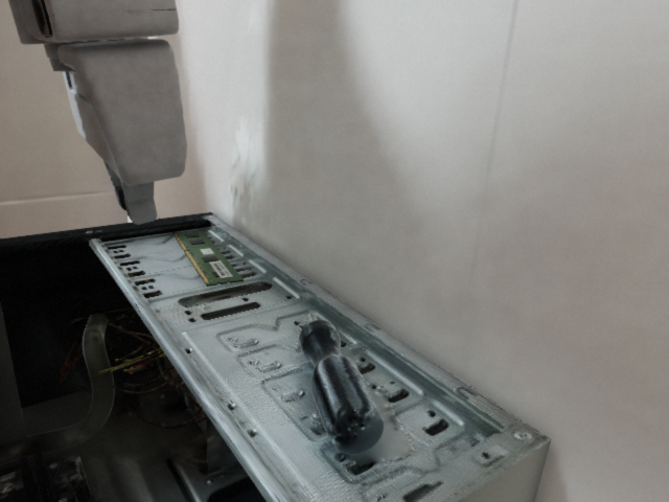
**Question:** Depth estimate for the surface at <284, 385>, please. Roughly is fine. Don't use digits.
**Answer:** Eleven inches

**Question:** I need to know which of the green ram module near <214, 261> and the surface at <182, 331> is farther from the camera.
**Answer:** The green ram module near <214, 261>

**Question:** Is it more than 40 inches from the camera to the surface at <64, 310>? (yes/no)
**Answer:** No

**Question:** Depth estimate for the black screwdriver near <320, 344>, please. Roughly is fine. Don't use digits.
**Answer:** Eleven inches

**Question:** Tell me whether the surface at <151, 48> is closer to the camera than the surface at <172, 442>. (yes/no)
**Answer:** Yes

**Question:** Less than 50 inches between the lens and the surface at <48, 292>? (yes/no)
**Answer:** Yes

